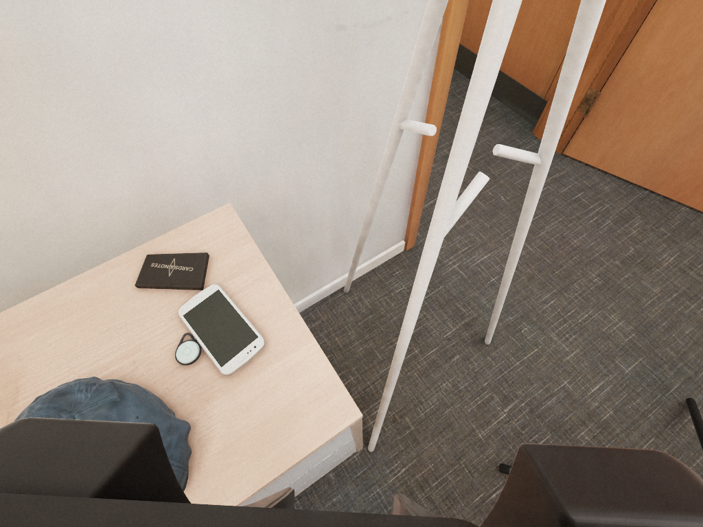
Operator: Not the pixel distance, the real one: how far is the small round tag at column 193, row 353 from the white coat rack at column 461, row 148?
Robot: About 16 inches
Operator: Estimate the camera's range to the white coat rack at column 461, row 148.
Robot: About 12 inches
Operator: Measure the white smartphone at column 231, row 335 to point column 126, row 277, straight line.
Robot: About 8 inches
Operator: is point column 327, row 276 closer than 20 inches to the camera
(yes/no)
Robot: No
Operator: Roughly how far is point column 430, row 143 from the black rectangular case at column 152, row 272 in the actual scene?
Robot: About 28 inches
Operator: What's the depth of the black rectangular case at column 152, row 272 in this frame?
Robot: About 21 inches
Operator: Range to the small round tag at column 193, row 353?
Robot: About 19 inches
